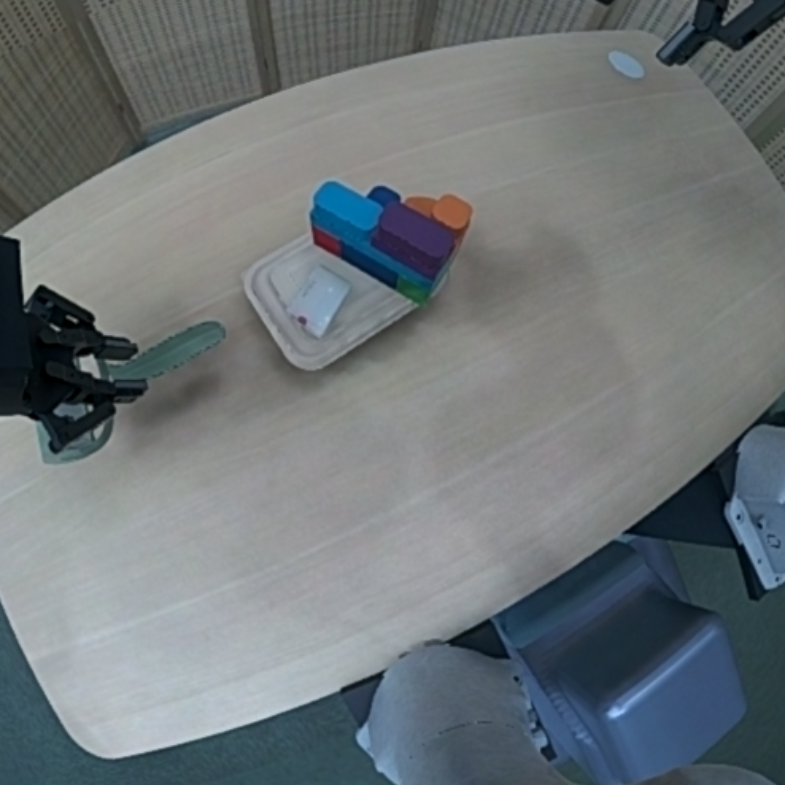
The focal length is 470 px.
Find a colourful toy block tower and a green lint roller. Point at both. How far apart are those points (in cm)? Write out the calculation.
Colourful toy block tower: at (382, 251), depth ≈ 38.3 cm
Green lint roller: at (145, 366), depth ≈ 38.8 cm
Gap across the image ≈ 23.2 cm
Depth gap = 38.8 - 38.3 = 0.5 cm
Total distance = sqrt(gap across the image^2 + depth gap^2) = sqrt(23.2^2 + 0.5^2) = 23.2 cm
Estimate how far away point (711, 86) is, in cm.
77.2
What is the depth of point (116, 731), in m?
0.387
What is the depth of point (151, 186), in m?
0.512
